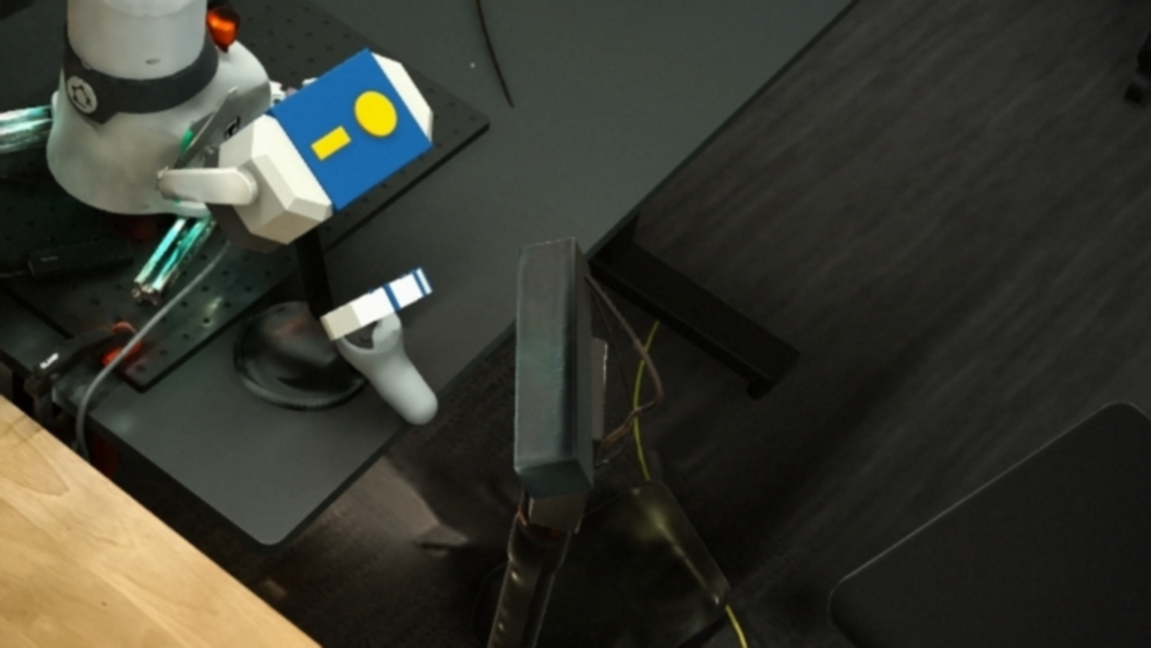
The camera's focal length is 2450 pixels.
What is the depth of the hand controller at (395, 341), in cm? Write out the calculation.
Real size ~ 11.8 cm
Opposite edges: (369, 289), (433, 416)
Size in pixels = sqrt((433 - 369)**2 + (416 - 289)**2) = 142 px
Distance from the camera = focal length * real size / size in pixels = 2450 * 11.8 / 142 = 203.6 cm
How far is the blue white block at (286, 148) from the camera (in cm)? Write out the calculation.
Real size ~ 19.8 cm
Opposite edges: (205, 203), (404, 70)
Size in pixels = sqrt((404 - 205)**2 + (203 - 70)**2) = 239 px
Distance from the camera = focal length * real size / size in pixels = 2450 * 19.8 / 239 = 203.0 cm
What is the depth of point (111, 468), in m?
2.116
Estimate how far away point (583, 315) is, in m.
1.460
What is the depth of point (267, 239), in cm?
194.1
